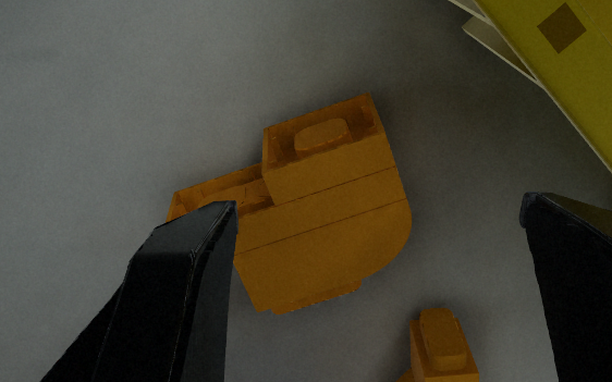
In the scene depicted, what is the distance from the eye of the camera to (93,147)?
198 mm

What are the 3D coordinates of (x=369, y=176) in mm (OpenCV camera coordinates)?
(15, -3, 166)

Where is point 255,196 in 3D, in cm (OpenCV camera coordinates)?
(-1.3, 0.1, 18.1)

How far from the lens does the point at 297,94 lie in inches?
7.59

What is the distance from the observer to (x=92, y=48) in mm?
188

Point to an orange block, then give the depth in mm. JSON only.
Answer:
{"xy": [304, 237], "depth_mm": 173}

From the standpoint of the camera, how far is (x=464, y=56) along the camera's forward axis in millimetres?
189

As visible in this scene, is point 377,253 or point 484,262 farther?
point 484,262

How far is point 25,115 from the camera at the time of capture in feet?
0.639

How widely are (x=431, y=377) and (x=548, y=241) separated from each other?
0.105 metres

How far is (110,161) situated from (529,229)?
133 mm

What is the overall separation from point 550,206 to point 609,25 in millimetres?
107

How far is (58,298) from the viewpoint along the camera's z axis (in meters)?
0.217

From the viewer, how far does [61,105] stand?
194 mm

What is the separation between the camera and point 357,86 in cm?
19.2

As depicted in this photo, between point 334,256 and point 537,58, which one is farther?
point 334,256

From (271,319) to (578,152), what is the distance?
0.346 feet

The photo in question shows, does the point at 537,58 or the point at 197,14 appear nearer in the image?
the point at 537,58
